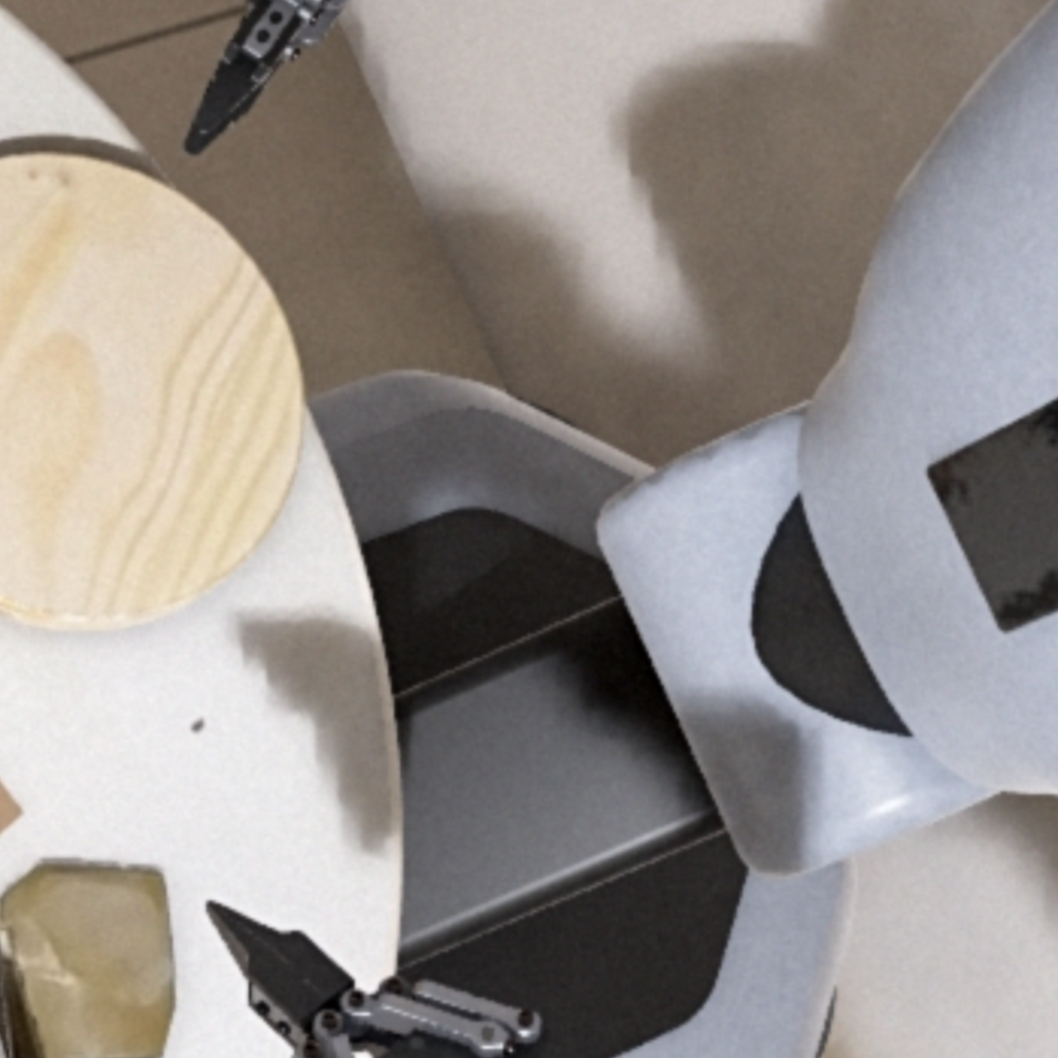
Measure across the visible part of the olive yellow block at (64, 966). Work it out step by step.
Actual span ≈ 7.3 cm
Edges: (0, 973), (175, 956)
Span in pixels = √((175 − 0)² + (973 − 956)²) = 176 px
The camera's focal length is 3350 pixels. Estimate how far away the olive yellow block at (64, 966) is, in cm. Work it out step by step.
Depth = focal length × actual span ÷ span in pixels = 3350 × 7.3 ÷ 176 = 138.9 cm
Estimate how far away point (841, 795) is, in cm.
129.6
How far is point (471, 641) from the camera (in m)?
1.878
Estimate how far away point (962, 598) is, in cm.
111.4
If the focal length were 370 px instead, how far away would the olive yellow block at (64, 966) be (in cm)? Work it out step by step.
Depth = focal length × actual span ÷ span in pixels = 370 × 7.3 ÷ 176 = 15.3 cm
